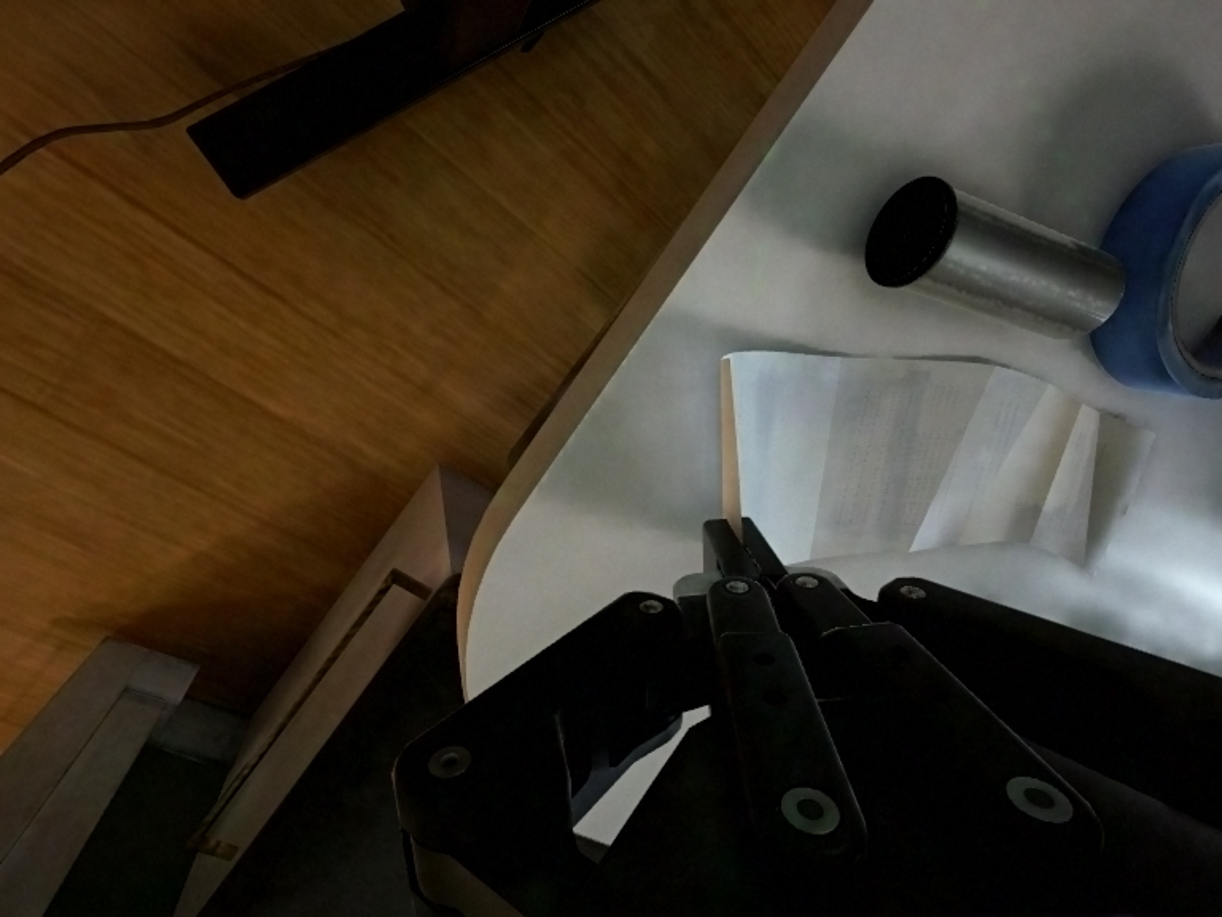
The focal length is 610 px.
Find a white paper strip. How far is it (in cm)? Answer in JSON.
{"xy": [1011, 475], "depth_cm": 25.6}
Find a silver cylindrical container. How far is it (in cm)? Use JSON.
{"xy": [963, 260], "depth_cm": 18.5}
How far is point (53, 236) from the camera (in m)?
0.695
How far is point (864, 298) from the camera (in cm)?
21.5
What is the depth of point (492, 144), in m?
0.810
